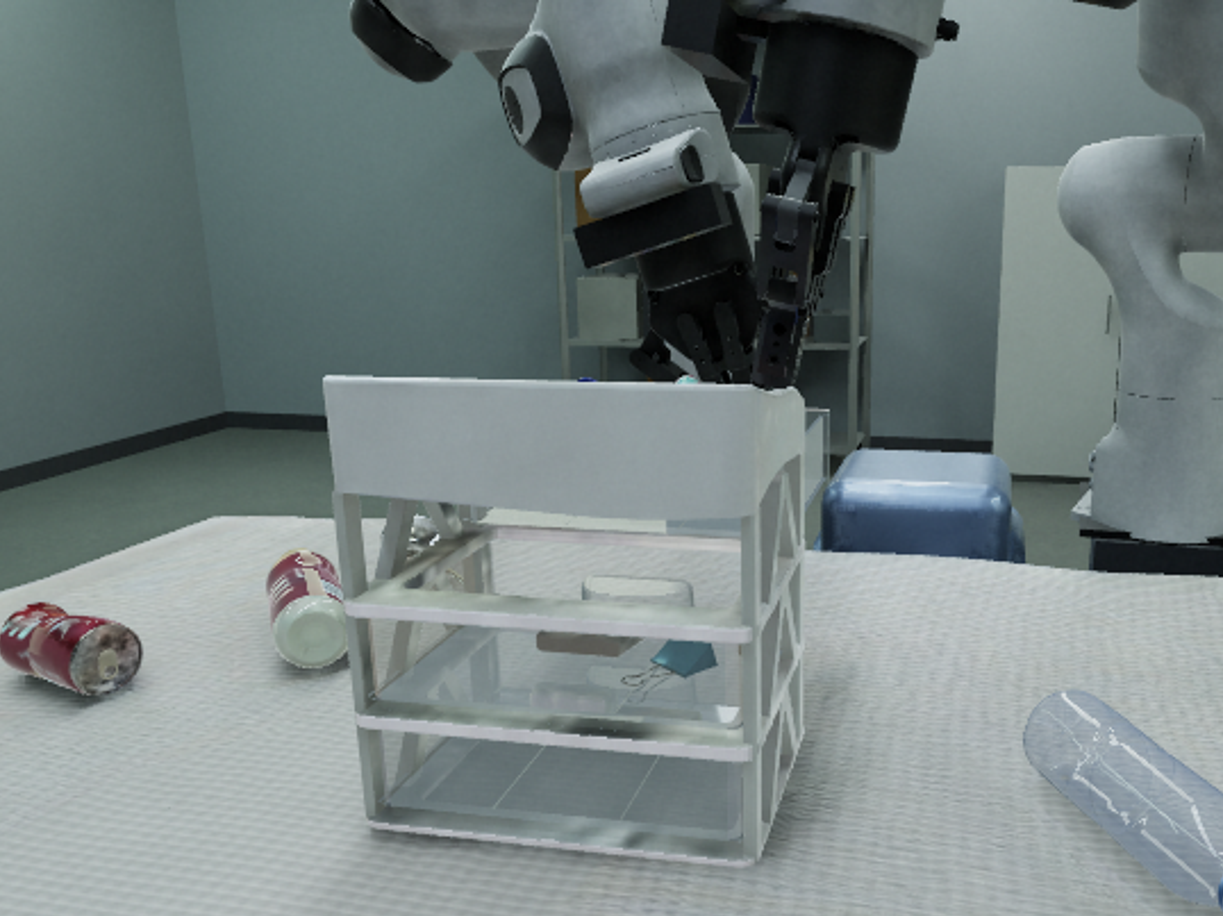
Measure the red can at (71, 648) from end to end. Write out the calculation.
True span ≈ 9.8 cm
Edge pixels: (2, 625), (138, 670)
Span in pixels = √((138 - 2)² + (670 - 625)²) = 143 px
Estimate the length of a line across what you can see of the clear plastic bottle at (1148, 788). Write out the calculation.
True span ≈ 5.1 cm
Edge pixels: (1110, 836), (1174, 757)
Span in pixels = √((1174 - 1110)² + (836 - 757)²) = 102 px
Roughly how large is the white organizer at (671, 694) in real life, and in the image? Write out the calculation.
True span ≈ 24.0 cm
Edge pixels: (345, 616), (801, 627)
Span in pixels = √((801 - 345)² + (627 - 616)²) = 456 px
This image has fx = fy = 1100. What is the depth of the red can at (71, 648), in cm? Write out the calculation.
Distance = focal length · true span / span in pixels = 1100 · 9.8 / 143 = 75.4 cm
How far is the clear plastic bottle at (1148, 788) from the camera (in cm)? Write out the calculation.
Distance = focal length · true span / span in pixels = 1100 · 5.1 / 102 = 55.0 cm
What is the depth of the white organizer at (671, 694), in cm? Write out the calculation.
Distance = focal length · true span / span in pixels = 1100 · 24.0 / 456 = 57.9 cm
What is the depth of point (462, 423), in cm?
52.2
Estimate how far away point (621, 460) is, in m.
0.51
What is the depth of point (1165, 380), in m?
1.07
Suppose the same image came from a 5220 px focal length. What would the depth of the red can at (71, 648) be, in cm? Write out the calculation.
Distance = focal length · true span / span in pixels = 5220 · 9.8 / 143 = 357.7 cm
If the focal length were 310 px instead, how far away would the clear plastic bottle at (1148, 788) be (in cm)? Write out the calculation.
Distance = focal length · true span / span in pixels = 310 · 5.1 / 102 = 15.5 cm
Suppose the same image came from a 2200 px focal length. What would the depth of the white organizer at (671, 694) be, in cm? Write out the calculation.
Distance = focal length · true span / span in pixels = 2200 · 24.0 / 456 = 115.8 cm
